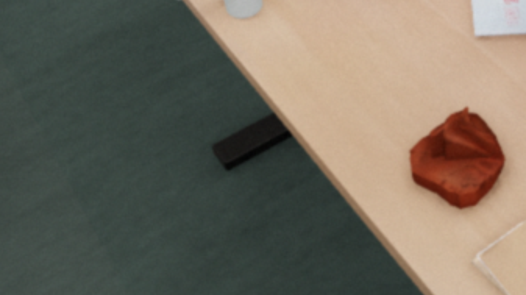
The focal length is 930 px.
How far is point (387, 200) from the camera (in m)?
1.055
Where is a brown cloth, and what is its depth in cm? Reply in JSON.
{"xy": [458, 159], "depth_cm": 104.9}
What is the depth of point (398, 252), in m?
1.002
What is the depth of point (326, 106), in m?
1.181
